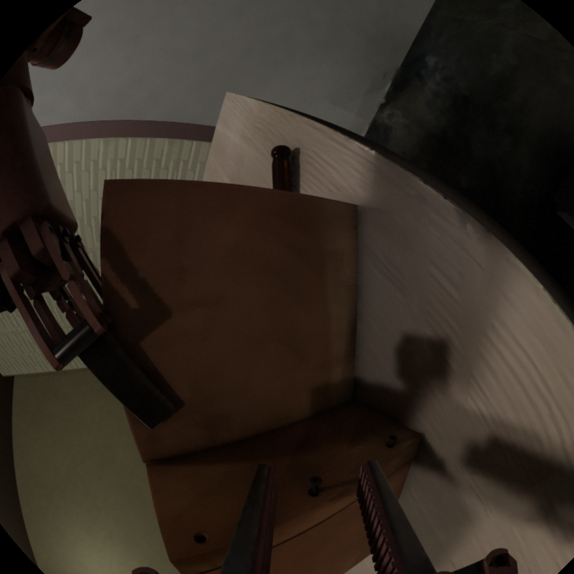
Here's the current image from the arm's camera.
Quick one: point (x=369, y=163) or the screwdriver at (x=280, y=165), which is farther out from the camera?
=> screwdriver at (x=280, y=165)
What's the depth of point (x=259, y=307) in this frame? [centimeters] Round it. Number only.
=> 16
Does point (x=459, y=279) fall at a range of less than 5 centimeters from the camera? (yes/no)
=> No
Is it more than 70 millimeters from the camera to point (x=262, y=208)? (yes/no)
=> Yes
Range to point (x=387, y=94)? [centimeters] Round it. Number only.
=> 129
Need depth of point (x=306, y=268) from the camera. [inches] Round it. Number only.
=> 7
